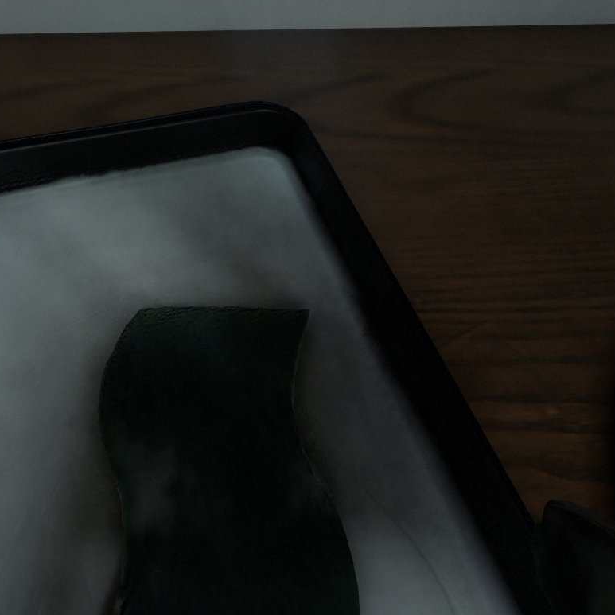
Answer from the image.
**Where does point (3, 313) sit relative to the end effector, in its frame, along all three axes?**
left 0.105 metres, then up 0.005 metres, then forward 0.107 metres

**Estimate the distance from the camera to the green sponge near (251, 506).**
approx. 0.125 metres

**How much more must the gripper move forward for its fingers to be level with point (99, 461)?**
approx. 0.069 metres

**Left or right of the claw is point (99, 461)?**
left

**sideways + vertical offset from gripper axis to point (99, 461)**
left 0.055 metres, then down 0.034 metres

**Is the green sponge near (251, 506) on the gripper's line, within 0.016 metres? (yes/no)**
no

